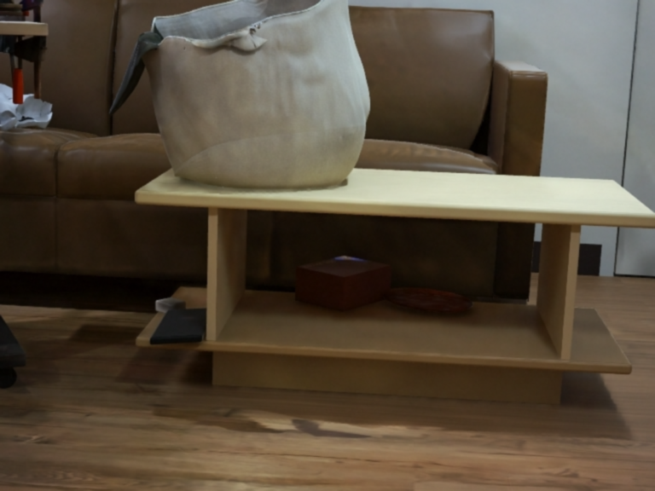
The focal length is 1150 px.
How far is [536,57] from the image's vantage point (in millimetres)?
3646

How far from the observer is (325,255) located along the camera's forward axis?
301.8cm

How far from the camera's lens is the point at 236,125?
2330mm

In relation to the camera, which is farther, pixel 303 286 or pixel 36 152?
pixel 36 152

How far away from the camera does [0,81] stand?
3545 millimetres

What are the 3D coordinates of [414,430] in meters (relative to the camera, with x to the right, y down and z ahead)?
(0.175, 0.371, 2.294)

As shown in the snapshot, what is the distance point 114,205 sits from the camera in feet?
9.957

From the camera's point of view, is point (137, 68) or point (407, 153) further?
point (407, 153)

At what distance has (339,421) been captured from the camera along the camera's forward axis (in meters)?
2.331

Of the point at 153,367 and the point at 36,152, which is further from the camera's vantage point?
the point at 36,152

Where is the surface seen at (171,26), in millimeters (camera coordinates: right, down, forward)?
(-338, -474, 2486)

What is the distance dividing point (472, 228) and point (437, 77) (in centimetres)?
66.7

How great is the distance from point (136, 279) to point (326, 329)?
3.643 ft

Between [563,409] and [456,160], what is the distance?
796mm

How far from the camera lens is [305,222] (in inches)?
118.28

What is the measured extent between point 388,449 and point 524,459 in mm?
257

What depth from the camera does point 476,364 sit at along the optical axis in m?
2.383
